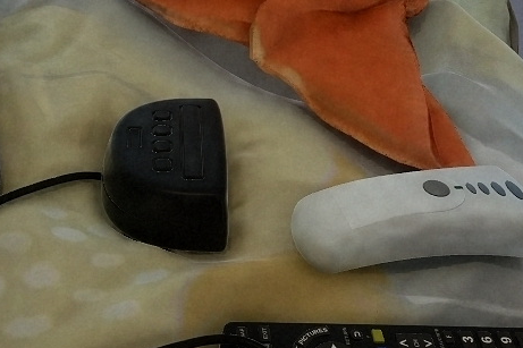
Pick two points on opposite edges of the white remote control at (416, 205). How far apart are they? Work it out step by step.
Real size ≈ 4.8 cm
Edges: (414, 171), (421, 257)
Size in pixels = √((421 - 414)² + (257 - 171)²) = 86 px
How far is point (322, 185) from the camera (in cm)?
49.0
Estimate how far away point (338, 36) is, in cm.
56.4
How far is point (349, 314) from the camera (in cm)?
41.7
